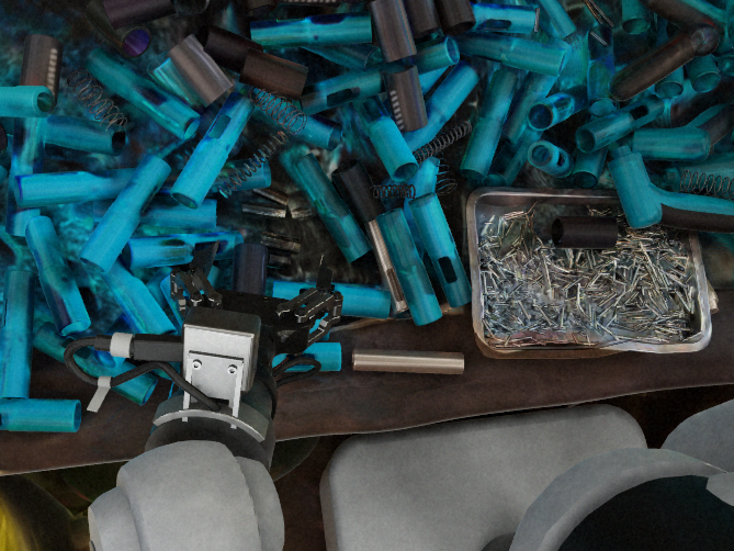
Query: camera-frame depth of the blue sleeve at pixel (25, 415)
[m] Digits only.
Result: 0.715
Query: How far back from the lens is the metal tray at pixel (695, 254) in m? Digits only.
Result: 0.853
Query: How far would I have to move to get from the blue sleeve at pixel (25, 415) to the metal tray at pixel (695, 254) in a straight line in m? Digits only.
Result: 0.685
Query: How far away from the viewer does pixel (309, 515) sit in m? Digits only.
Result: 1.330
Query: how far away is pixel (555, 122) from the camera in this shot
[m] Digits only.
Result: 0.833
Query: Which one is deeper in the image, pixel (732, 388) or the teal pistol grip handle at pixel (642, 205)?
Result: pixel (732, 388)
